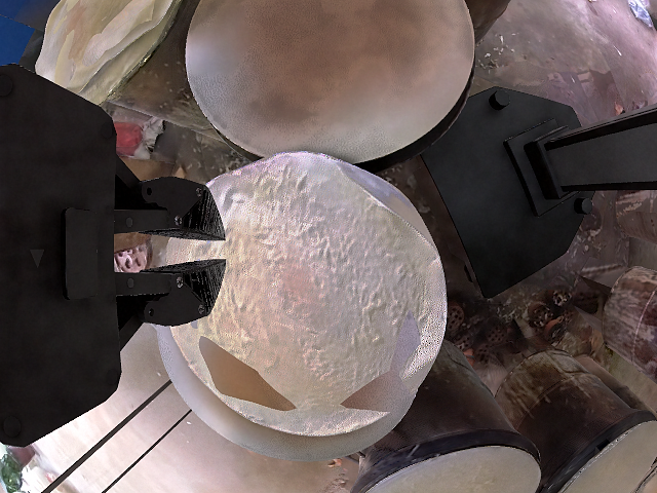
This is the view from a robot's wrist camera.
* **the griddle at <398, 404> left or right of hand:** Right
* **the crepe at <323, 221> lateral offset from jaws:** Right 53 mm
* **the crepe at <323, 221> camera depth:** 357 mm
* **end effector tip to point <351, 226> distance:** 188 mm
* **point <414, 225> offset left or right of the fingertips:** Right 157 mm
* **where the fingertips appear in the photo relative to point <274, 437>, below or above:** Above
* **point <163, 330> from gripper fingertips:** 307 mm
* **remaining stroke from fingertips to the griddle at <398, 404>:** 200 mm
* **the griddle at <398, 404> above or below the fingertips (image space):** Below
